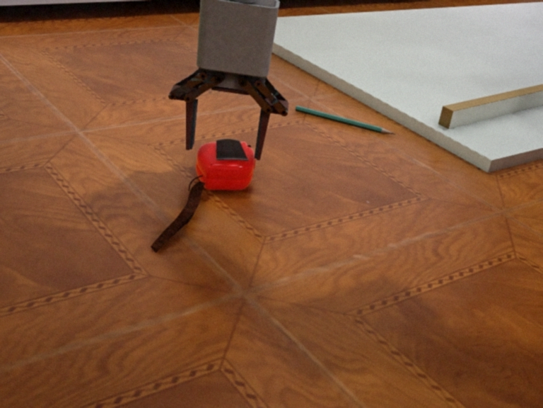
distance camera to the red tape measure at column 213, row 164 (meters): 0.88
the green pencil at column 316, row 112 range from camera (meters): 1.15
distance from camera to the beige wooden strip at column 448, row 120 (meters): 1.12
